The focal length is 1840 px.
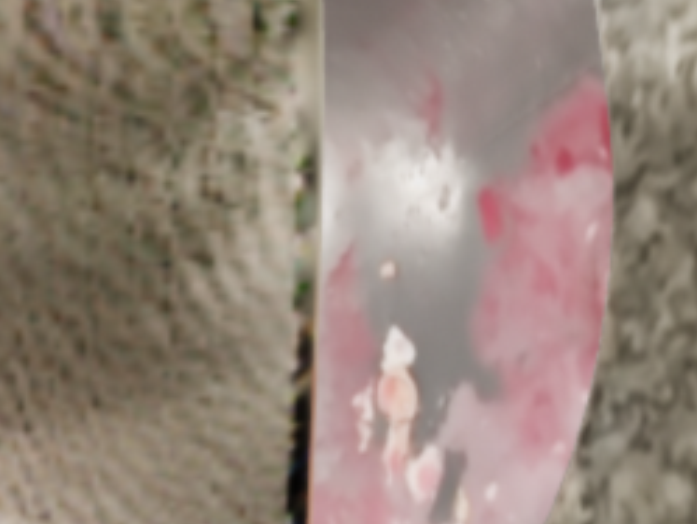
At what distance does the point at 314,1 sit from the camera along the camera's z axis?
0.315 ft

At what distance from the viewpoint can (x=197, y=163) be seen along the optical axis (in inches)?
3.70

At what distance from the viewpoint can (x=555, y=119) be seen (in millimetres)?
708

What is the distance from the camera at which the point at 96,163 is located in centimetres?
9.3

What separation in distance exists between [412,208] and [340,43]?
7.9 centimetres

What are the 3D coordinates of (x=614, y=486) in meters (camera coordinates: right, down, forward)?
(0.048, 0.040, 0.340)

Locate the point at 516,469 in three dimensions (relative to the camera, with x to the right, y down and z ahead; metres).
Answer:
(0.064, 0.079, 0.717)

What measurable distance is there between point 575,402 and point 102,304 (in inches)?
23.92

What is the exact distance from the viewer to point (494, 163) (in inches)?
29.27

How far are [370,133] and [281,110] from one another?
71.2cm

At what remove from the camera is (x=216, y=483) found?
0.328 feet

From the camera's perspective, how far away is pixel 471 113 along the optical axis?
753 mm

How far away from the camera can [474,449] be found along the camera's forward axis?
0.741 m

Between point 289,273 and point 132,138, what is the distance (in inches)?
0.43

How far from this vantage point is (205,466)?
0.326 feet

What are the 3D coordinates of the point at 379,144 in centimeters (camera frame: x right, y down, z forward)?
(1.3, -5.1, 80.5)

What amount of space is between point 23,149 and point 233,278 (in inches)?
0.51
